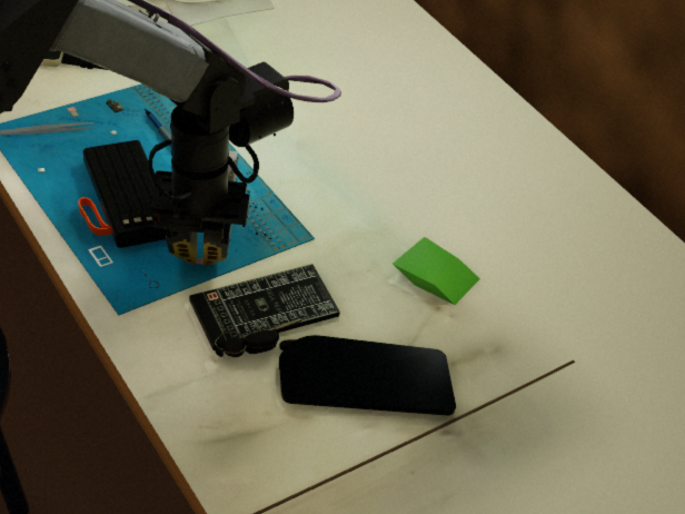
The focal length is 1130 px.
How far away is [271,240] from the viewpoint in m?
1.31

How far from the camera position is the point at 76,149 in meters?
1.39

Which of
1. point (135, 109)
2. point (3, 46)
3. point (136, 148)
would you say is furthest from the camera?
point (135, 109)

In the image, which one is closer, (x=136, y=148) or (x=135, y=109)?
(x=136, y=148)

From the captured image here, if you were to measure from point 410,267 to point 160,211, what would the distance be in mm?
287

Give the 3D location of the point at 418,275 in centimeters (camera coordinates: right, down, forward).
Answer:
(8.6, 2.1, 127.3)

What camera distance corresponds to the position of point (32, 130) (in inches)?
54.96

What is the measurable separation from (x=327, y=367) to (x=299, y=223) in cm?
23.0

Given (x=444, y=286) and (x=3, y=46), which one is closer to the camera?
(x=3, y=46)

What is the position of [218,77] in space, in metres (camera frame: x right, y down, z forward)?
(-0.114, -0.166, 1.066)

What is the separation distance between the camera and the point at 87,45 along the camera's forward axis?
94.6 centimetres

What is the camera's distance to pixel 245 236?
51.64 inches

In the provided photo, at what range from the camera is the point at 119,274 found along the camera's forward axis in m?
1.25

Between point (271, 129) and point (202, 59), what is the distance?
0.15 metres

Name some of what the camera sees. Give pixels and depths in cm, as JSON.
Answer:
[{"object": "black phone", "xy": [366, 376], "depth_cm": 116.6}, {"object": "green angular block", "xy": [439, 272], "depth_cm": 128.0}, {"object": "black power bank", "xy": [133, 238], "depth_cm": 127.5}]

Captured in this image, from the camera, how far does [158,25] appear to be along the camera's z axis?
100.4 centimetres

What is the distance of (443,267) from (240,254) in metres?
0.23

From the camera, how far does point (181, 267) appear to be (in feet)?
4.15
